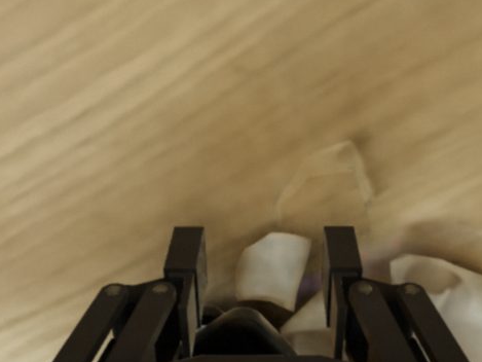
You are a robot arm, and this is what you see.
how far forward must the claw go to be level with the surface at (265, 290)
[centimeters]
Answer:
0.9 cm.
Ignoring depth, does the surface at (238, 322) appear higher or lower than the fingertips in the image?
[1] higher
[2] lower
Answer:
[2] lower
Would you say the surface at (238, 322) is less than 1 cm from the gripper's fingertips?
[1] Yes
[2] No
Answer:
[2] No
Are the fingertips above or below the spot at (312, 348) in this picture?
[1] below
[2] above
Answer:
[2] above
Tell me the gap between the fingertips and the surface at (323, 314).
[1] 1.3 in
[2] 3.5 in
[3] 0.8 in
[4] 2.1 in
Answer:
[1] 1.3 in
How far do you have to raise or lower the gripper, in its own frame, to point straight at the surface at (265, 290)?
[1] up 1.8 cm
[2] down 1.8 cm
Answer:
[2] down 1.8 cm
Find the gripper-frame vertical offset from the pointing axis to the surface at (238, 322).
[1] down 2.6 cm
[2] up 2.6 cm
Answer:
[1] down 2.6 cm
